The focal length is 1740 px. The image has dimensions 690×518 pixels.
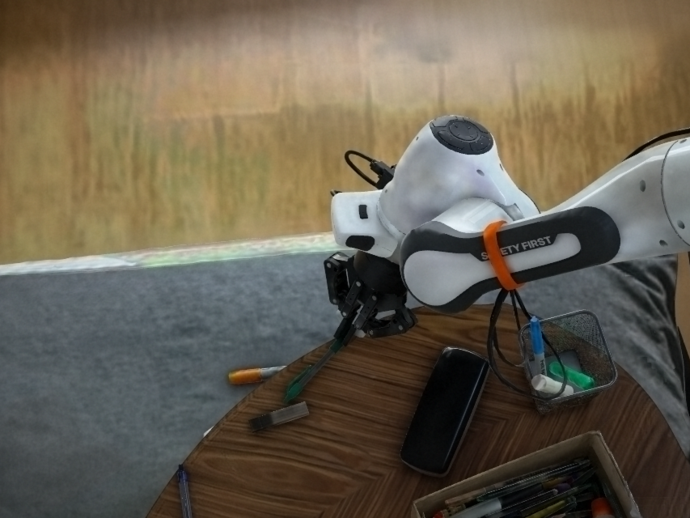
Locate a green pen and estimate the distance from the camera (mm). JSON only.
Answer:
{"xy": [302, 382], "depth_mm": 2087}

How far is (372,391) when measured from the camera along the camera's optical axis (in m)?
2.107

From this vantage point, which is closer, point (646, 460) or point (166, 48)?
point (646, 460)

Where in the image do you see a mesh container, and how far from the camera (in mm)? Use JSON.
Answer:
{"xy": [577, 400], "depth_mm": 2040}

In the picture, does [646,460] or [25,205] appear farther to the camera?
[25,205]

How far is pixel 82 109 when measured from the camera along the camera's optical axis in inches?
130.46

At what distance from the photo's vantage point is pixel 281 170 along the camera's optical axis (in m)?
3.260

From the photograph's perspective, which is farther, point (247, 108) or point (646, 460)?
point (247, 108)

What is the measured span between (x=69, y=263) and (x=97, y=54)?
0.708 metres

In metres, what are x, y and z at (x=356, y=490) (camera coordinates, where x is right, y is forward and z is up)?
(0.013, 2.063, -0.275)

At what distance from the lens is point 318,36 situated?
3356 mm

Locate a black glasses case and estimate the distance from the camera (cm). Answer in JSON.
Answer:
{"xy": [448, 430], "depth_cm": 205.5}

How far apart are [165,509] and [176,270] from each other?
73.4 cm

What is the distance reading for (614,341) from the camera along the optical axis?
265.1cm

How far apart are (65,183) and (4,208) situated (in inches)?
4.87

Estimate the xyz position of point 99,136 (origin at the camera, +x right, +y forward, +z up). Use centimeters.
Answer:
(-46.6, 329.3, 23.3)

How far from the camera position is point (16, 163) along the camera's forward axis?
10.753 feet

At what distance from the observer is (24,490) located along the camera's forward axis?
8.373ft

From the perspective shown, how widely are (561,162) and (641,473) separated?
125.9cm

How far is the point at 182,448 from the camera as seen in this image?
257.4cm
